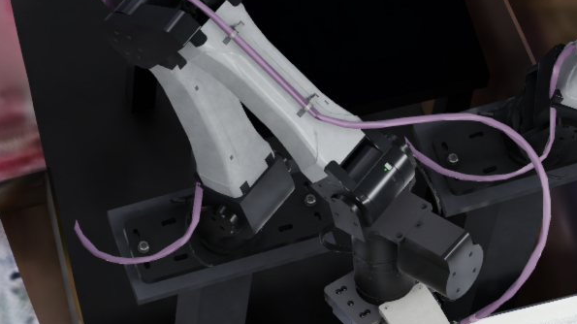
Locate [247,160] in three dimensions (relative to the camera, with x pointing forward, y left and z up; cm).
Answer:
(376.5, 3.9, 0.1)

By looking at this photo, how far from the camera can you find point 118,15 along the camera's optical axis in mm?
3609

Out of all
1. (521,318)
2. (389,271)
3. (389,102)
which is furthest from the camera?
(389,102)

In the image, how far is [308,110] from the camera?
3575 mm

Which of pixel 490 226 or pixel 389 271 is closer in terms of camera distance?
pixel 389 271

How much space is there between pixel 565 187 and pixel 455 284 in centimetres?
72.4

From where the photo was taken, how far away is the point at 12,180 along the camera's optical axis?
434.5cm

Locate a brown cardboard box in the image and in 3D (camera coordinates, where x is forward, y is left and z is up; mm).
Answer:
(0,201), at (4390, 323, -44)

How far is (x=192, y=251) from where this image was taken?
3839 mm

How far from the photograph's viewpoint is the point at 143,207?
3.961m

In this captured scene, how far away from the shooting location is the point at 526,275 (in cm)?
361.2

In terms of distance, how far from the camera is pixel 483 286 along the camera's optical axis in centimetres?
427.7

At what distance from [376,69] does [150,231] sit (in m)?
0.542

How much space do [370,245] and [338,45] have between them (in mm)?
753

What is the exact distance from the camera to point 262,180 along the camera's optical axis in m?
3.786

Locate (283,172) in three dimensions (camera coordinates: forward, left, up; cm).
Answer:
(380.6, 0.5, -1.0)

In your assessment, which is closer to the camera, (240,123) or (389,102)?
(240,123)

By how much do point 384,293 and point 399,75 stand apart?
0.703 m
